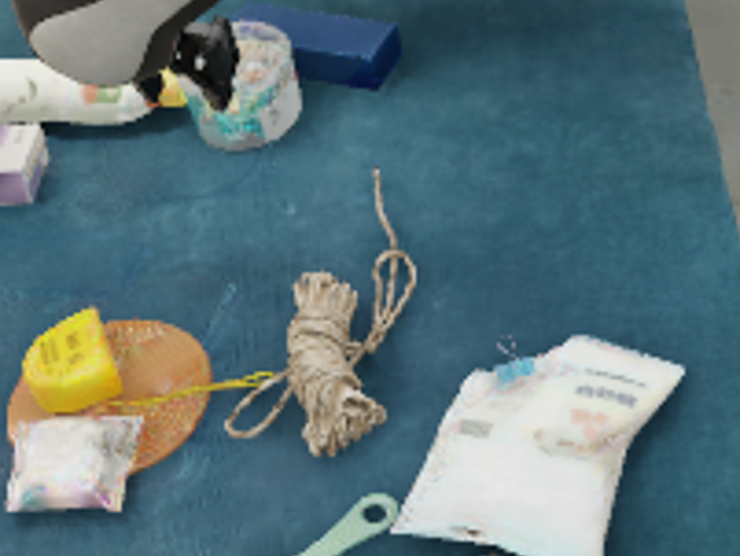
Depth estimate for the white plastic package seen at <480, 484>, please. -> 1.11 m
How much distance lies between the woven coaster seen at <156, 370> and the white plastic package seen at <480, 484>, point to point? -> 0.30 m
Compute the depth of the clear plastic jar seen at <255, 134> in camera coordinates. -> 1.45 m
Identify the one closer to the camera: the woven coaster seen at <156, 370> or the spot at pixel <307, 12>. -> The woven coaster seen at <156, 370>
